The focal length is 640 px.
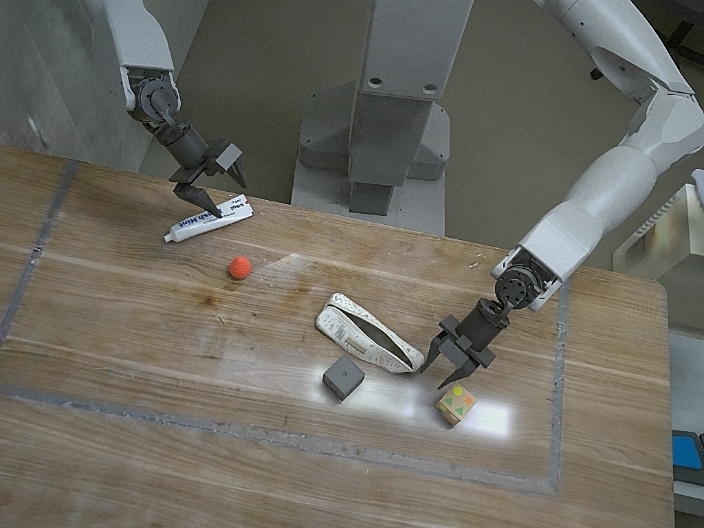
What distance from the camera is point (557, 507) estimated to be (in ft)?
3.692

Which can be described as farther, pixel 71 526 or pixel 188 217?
pixel 188 217

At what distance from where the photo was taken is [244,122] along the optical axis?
96.96 inches

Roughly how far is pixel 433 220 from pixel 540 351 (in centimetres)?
88.5

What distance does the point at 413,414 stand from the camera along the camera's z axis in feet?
3.840

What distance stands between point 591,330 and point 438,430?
379 millimetres

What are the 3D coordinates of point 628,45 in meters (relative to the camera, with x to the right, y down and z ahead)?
(0.489, -0.386, 1.131)

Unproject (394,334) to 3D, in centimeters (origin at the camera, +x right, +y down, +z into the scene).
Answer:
(8.1, 13.3, 120.7)

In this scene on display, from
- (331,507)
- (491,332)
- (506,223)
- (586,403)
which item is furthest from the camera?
(506,223)

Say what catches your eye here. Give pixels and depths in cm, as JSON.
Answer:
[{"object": "puzzle cube", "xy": [460, 408], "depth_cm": 113.3}, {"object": "pen bag", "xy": [360, 343], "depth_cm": 118.5}, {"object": "dark grey block", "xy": [344, 373], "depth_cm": 113.9}]

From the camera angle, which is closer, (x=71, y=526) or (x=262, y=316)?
(x=71, y=526)

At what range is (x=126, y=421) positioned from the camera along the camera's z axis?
44.08 inches

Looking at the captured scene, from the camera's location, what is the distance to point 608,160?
1063 mm

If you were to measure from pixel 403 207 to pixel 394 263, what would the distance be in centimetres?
80.3

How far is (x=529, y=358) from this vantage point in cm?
123.7

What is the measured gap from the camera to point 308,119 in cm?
204.6

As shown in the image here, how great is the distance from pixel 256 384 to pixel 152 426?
0.191 m

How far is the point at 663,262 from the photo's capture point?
197.2cm
